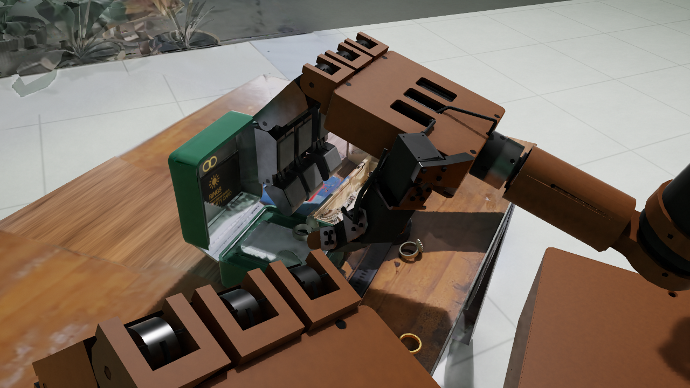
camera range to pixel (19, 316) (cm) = 48.0
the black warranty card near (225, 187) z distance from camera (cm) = 53.4
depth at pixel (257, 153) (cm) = 49.4
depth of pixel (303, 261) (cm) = 49.5
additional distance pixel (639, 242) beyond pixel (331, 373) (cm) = 19.6
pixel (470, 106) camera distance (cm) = 45.7
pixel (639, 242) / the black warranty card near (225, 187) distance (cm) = 37.8
